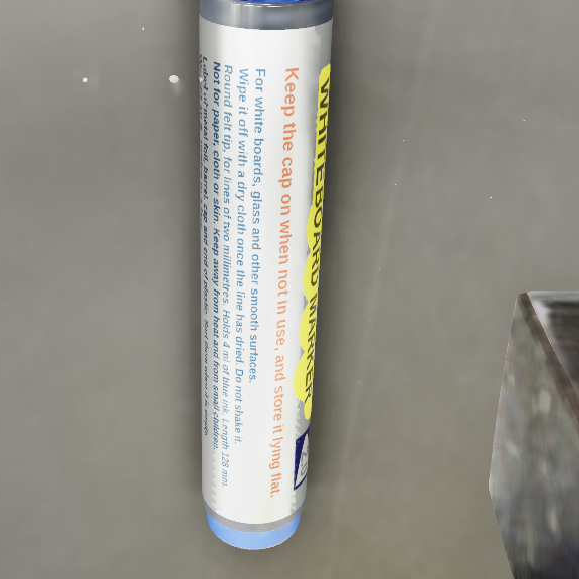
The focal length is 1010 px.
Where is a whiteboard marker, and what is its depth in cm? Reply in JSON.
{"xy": [252, 230], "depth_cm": 14.2}
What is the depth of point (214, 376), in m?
0.157
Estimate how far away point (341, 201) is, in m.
0.160
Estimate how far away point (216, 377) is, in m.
0.157
